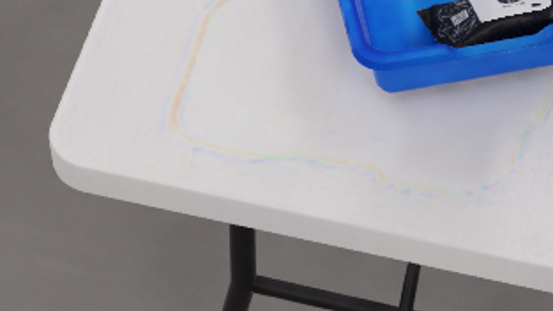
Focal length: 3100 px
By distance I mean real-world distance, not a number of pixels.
**How far would I have to move to get from point <433, 41> to point <108, 258> in a straight line? Roughly is fine. Use a full sentence.**
Going straight from point <433, 41> to point <108, 258> covers 0.9 meters.

**Given point <440, 135> and point <108, 258>, return the one closer to the camera. Use a full sentence.**
Of point <440, 135> and point <108, 258>, the lower depth value goes to point <440, 135>.

**How far back from the lens is point <431, 149>? Roughly is fine. Use a full sentence.**
The camera depth at point <431, 149> is 2.6 meters.

**Depth to point <433, 41>, please. Roughly is fine. Use a full sentence.**
From where the picture was taken, point <433, 41> is about 2.7 meters away.

**Estimate the distance between the camera and point <515, 255>. Roughly is fine. Use a full sentence.**
Along the camera's viewing axis, point <515, 255> is 2.5 meters out.

**Estimate the distance between the camera and point <484, 53>. Roughly is fine. Use a full sentence.**
Point <484, 53> has a depth from the camera of 2.6 meters.

**need distance point <431, 149> to point <435, 257>
Roughly is fine. Use a full sentence.**
Point <431, 149> and point <435, 257> sit about 0.1 meters from each other.

**What's the z-distance of point <435, 257> from the camera? Roughly is fine. Use a full sentence.**
The estimated depth of point <435, 257> from the camera is 2.6 meters.

